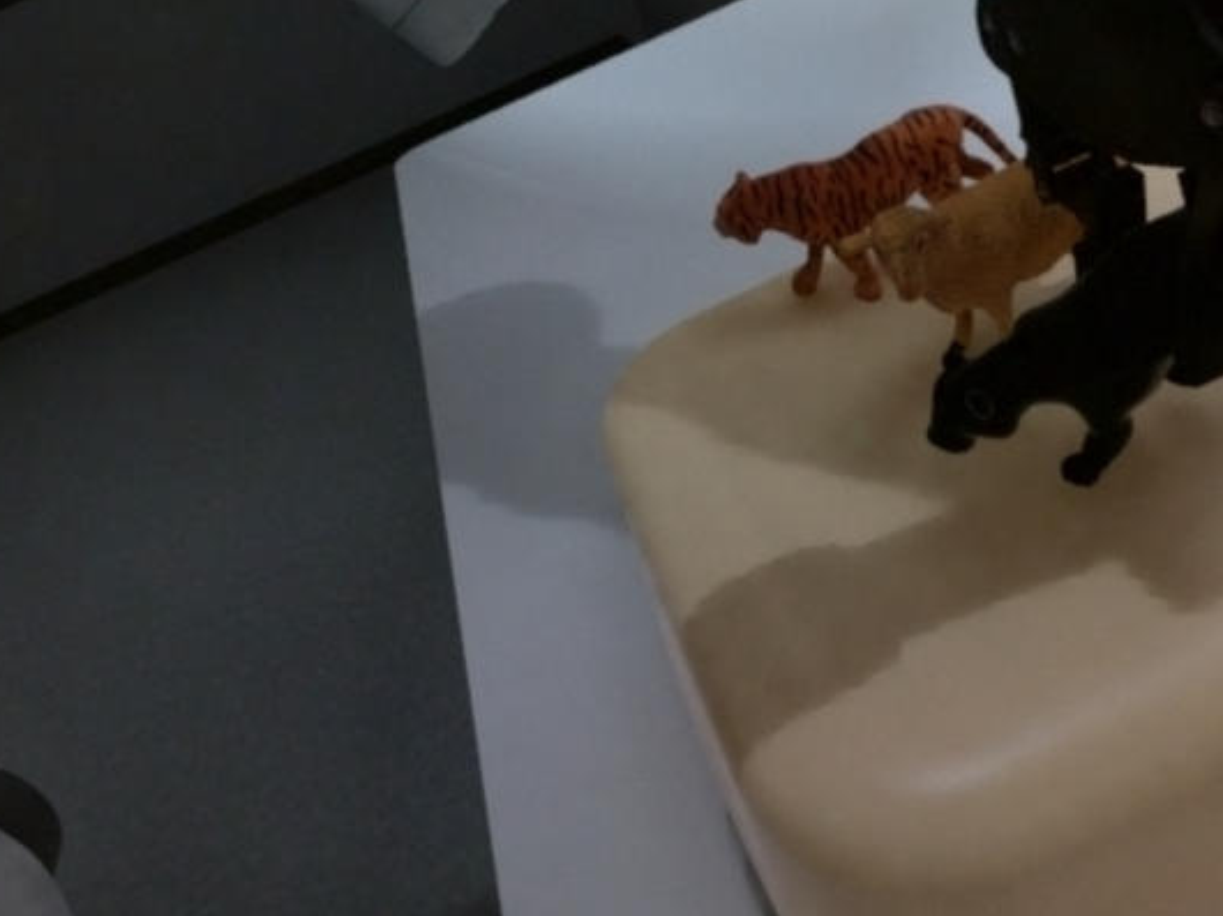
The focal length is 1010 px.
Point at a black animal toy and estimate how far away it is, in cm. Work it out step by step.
Location: (1097, 333)
Opposite edges: (1041, 302), (1132, 438)
Apparent size = sqrt((1132 - 1041)^2 + (438 - 302)^2) = 164 px
Actual size ≈ 3.8 cm
Distance = focal length * actual size / apparent size = 1010 * 3.8 / 164 = 23.4 cm
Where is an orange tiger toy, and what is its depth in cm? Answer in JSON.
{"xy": [880, 167], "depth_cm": 32.4}
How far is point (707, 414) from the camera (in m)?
0.327
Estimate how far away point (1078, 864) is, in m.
0.205
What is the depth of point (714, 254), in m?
0.577
